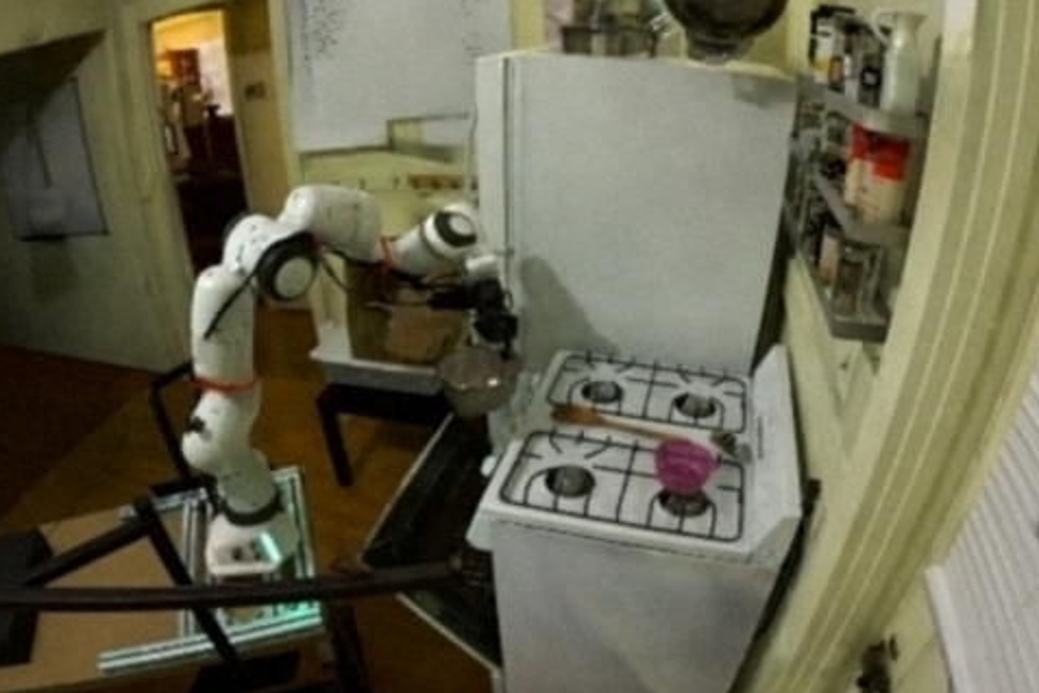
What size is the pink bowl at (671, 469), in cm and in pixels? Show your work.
True size: about 11.2 cm
Opposite edges: (656, 467), (713, 467)
Size in the image = 713 - 656 = 57 px
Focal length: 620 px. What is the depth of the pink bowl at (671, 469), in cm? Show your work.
Distance = focal length * true size / size in the image = 620 * 11.2 / 57 = 121.8 cm
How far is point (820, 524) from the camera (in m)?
0.960
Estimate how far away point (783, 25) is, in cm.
174.7
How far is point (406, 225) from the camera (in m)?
2.448
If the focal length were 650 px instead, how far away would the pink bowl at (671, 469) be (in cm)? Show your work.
Distance = focal length * true size / size in the image = 650 * 11.2 / 57 = 127.7 cm
